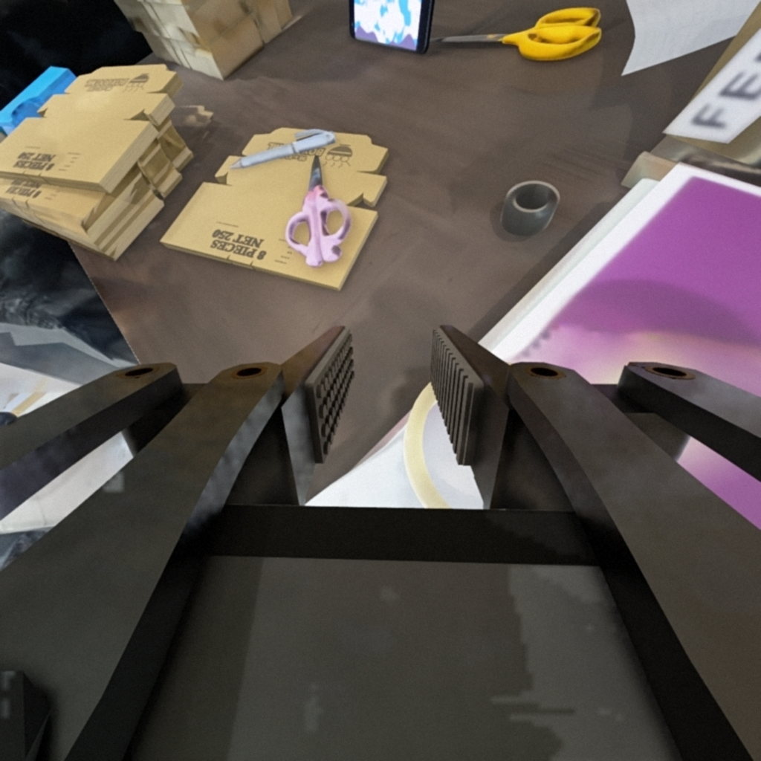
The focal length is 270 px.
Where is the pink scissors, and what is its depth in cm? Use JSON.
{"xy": [316, 192], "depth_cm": 30.1}
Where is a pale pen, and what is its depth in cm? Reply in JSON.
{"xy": [291, 146], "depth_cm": 34.3}
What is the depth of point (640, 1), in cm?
28.7
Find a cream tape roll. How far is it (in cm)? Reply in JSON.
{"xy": [414, 424], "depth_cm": 13.3}
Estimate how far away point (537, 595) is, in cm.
1.9
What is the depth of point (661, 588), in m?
0.015
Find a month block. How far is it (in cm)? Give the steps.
Location: (736, 93)
Edges: (711, 80), (754, 120)
Apparent span = sqrt((754 - 711)^2 + (120 - 80)^2) = 59 px
True span ≈ 4.3 cm
Distance = focal length * true span / apparent span = 270 * 4.3 / 59 = 19.7 cm
